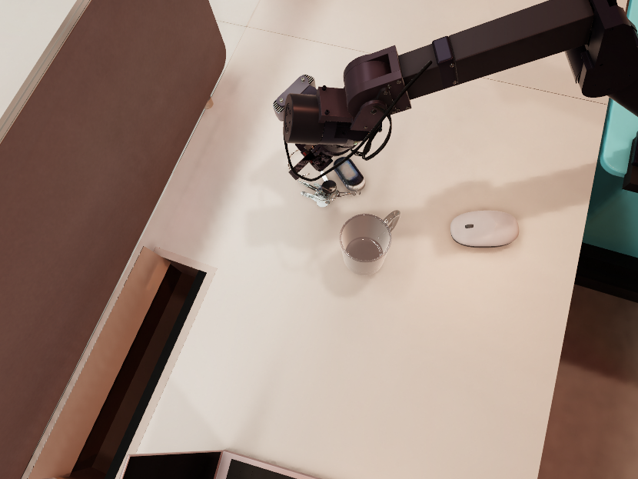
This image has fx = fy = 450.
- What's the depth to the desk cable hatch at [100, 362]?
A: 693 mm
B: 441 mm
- A
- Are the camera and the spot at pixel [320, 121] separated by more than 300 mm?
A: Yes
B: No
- A
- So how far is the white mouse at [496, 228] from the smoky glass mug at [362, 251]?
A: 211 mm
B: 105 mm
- A
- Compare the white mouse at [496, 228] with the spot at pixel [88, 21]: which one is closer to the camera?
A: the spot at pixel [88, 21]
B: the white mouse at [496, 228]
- A
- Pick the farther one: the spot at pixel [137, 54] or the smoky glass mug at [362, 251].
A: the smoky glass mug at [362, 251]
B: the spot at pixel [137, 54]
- A
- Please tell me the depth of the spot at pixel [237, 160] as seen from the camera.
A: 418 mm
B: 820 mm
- B
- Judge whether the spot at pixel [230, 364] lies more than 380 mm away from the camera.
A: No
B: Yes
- B
